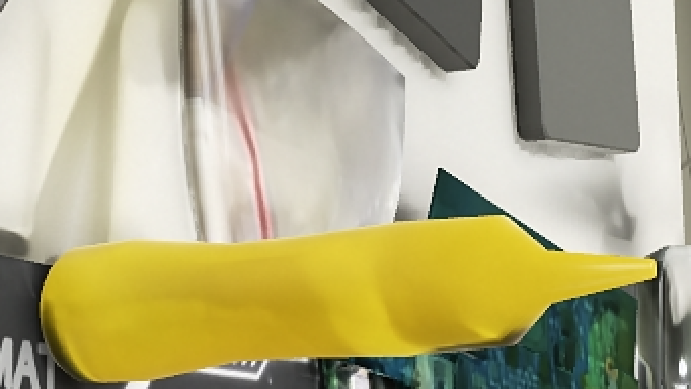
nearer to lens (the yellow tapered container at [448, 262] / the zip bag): the yellow tapered container
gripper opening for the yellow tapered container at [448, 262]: 29 millimetres
